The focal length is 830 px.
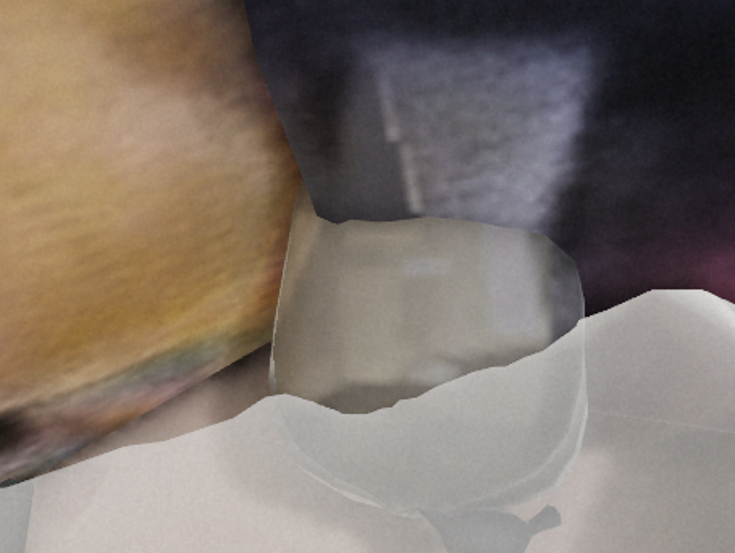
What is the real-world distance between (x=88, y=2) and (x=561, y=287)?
0.087m

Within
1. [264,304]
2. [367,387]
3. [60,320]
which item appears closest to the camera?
[367,387]

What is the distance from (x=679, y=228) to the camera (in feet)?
0.477

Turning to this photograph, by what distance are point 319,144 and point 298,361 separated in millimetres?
37

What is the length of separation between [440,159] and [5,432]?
11.1 cm

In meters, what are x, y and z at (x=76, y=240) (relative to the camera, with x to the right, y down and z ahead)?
(-0.050, -0.006, 0.144)

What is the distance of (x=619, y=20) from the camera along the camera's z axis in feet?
0.403

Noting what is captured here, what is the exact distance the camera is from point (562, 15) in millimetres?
121

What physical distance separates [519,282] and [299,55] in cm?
5.3

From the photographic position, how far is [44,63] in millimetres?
114

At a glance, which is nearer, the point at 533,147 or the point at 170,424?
the point at 533,147

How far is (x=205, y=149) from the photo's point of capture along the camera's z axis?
0.144m

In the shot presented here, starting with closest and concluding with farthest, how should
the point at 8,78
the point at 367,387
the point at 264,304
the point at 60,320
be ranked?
the point at 8,78, the point at 367,387, the point at 60,320, the point at 264,304

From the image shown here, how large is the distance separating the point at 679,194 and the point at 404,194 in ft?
0.156

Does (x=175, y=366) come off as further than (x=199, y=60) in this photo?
Yes

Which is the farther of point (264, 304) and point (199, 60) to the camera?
point (264, 304)

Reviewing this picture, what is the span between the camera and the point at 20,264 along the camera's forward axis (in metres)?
0.142

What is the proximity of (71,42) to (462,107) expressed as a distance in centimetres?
5.8

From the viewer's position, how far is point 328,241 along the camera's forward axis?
0.150 m

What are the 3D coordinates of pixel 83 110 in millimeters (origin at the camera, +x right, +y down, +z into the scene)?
(-41, -24, 124)

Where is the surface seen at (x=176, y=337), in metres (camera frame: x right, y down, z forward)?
(-0.042, 0.013, 0.186)

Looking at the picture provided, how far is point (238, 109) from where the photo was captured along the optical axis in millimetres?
140

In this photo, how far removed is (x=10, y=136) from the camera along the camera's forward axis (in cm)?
12.1
